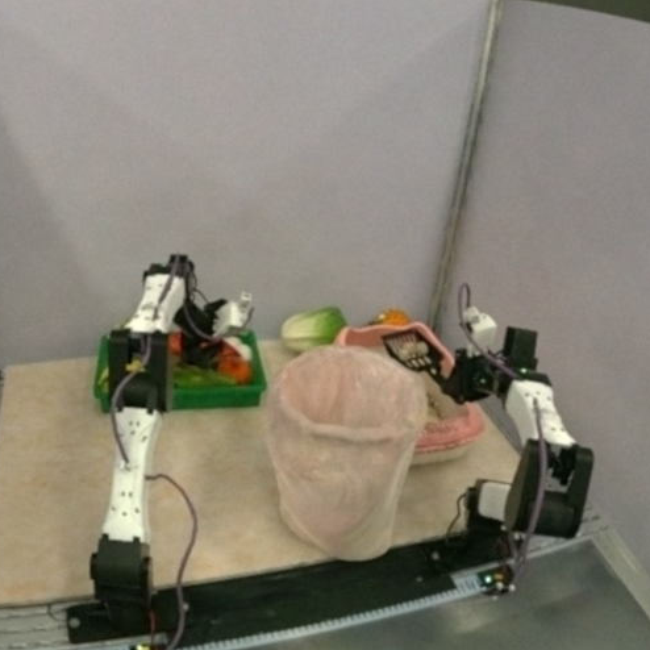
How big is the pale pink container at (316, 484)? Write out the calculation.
Physical span ≈ 33.5 cm
Opposite edges: (307, 540), (364, 348)
Span in pixels = √((364 − 307)² + (540 − 348)²) = 200 px
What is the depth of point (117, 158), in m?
1.221
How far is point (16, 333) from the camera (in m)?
1.394
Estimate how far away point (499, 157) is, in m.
1.339
